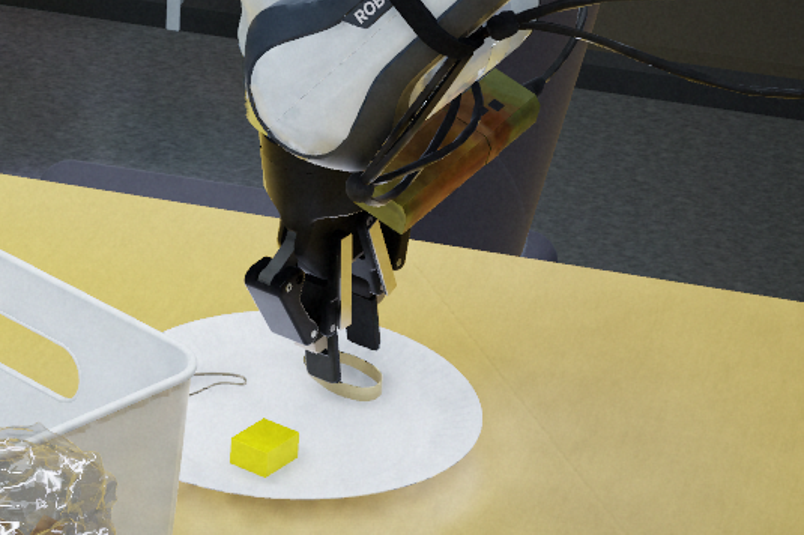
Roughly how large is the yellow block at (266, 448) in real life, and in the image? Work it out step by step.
Actual size ≈ 3.8 cm
Edges: (234, 435), (293, 459)
Apparent size = √((293 - 234)² + (459 - 435)²) = 64 px
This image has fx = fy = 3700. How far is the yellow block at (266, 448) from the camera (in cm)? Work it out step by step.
Depth = focal length × actual size / apparent size = 3700 × 3.8 / 64 = 219.7 cm
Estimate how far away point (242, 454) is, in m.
2.114
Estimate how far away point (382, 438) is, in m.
2.161
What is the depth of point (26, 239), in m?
2.380
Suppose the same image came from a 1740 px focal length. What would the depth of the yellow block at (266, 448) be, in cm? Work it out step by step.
Depth = focal length × actual size / apparent size = 1740 × 3.8 / 64 = 103.3 cm
